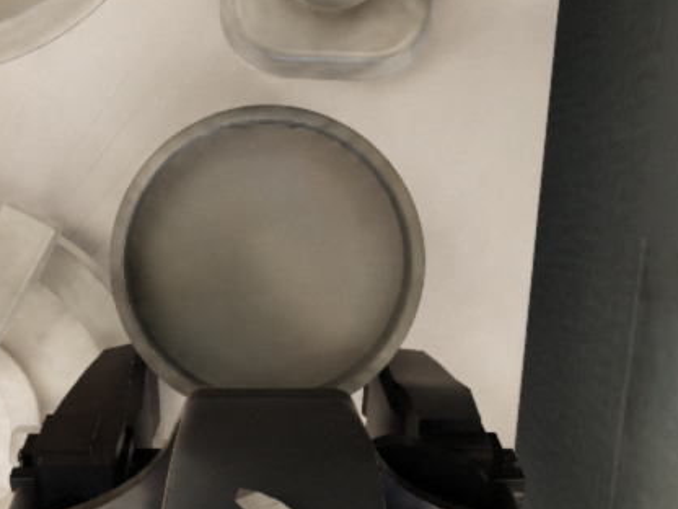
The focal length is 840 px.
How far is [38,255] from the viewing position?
0.721 ft

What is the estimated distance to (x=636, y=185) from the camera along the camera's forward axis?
0.334 meters

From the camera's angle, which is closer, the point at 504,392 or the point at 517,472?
the point at 517,472

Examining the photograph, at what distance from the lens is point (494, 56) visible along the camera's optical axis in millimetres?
252

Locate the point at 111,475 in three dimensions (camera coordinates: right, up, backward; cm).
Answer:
(-4.2, -4.1, -14.9)

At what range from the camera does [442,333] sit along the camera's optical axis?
0.846 ft

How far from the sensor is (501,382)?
0.261 meters

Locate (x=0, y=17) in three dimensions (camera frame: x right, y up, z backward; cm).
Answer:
(-10.7, 7.5, -26.1)

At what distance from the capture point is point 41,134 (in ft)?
0.791

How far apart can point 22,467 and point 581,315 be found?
0.284 metres

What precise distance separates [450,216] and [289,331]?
0.091 m

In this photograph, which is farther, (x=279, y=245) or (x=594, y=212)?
(x=594, y=212)

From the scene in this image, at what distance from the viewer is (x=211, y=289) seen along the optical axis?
0.177 m

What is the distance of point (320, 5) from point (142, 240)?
0.087m

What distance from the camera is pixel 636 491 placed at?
308 millimetres

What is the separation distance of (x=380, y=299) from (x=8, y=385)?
122mm

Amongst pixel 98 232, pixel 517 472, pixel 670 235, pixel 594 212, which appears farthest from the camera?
pixel 594 212

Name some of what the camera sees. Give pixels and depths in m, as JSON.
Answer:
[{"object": "metal can", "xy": [294, 237], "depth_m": 0.178}]
